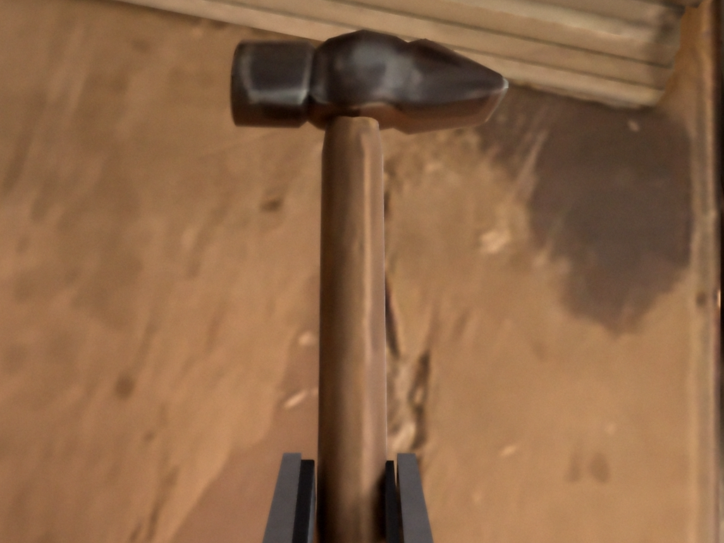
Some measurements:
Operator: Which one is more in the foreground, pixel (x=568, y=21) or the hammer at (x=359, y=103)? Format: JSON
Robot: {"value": "hammer at (x=359, y=103)"}
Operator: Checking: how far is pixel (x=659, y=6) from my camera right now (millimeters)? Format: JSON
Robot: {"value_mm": 251}
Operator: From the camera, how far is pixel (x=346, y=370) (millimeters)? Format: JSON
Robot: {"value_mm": 149}
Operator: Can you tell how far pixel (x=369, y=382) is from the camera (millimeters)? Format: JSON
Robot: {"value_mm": 150}
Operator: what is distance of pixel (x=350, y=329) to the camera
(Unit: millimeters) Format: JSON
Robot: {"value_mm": 151}
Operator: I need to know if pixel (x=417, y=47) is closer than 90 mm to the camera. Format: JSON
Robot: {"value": false}
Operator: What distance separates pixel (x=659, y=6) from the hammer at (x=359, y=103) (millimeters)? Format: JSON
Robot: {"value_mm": 154}
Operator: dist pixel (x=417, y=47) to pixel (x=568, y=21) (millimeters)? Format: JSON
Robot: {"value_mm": 123}
